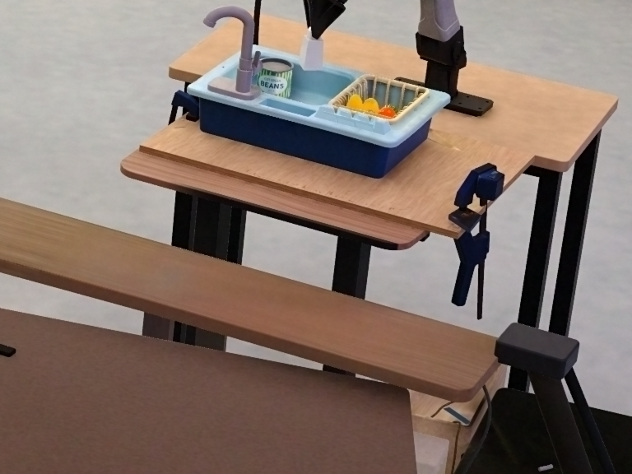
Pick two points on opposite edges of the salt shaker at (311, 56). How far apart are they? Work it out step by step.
True size ≈ 6.8 cm
Endpoints: (311, 32), (311, 70)
Apparent size = 70 - 32 = 38 px
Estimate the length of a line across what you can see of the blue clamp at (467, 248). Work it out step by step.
True size ≈ 25.3 cm
Endpoints: (458, 306), (481, 165)
Apparent size = √((481 - 458)² + (306 - 165)²) = 143 px
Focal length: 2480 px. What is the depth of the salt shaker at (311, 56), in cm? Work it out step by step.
Distance from the camera = focal length · true size / apparent size = 2480 · 6.8 / 38 = 443.8 cm
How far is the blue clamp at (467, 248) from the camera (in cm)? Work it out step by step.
Distance from the camera = focal length · true size / apparent size = 2480 · 25.3 / 143 = 438.8 cm
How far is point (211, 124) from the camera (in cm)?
433.6
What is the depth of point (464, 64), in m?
4.68
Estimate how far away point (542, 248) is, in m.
4.65
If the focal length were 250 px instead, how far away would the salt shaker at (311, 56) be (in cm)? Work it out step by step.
Distance from the camera = focal length · true size / apparent size = 250 · 6.8 / 38 = 44.7 cm
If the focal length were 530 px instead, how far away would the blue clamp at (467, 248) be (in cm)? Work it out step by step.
Distance from the camera = focal length · true size / apparent size = 530 · 25.3 / 143 = 93.8 cm
